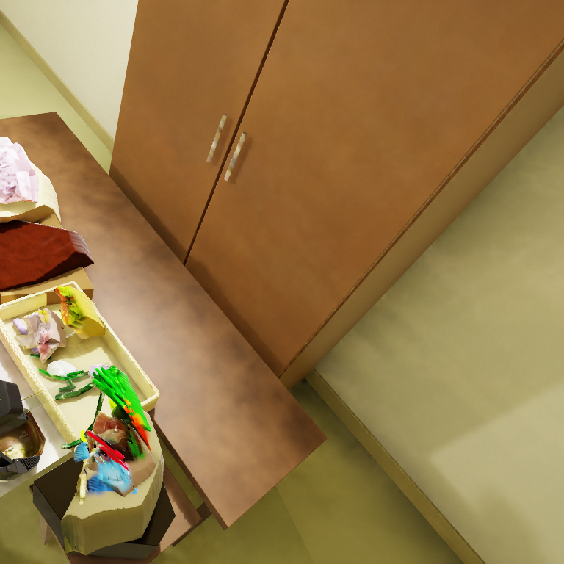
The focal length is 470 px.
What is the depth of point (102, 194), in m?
1.54
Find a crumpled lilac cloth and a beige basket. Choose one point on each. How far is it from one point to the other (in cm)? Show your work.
Crumpled lilac cloth: pixel (12, 183), depth ~ 117.3 cm
Beige basket: pixel (132, 446), depth ~ 86.7 cm
Offset in the image plane ~ 65.5 cm
Depth offset = 117.3 - 86.7 = 30.6 cm
Straight-line distance = sqrt(offset in the image plane**2 + depth offset**2) = sqrt(65.5**2 + 30.6**2) = 72.3 cm
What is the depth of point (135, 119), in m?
1.54
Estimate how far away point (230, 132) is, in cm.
123.8
